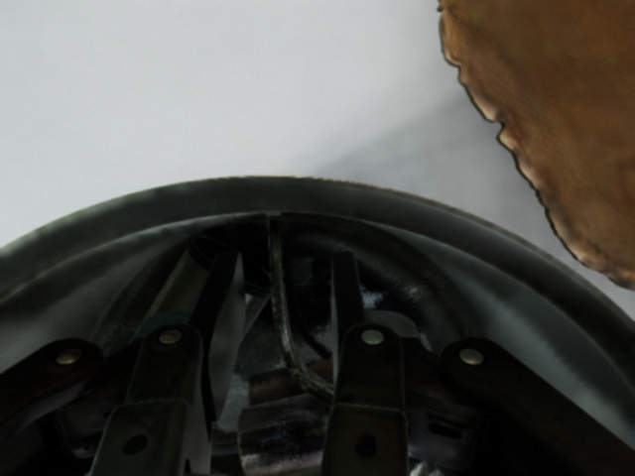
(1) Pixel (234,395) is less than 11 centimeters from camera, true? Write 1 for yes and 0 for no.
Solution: 0
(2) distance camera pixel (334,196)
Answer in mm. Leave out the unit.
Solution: 78
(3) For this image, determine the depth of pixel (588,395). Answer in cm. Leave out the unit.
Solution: 11.3
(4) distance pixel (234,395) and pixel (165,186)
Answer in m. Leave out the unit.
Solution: 0.134
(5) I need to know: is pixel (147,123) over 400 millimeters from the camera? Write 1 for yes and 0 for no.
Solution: 0
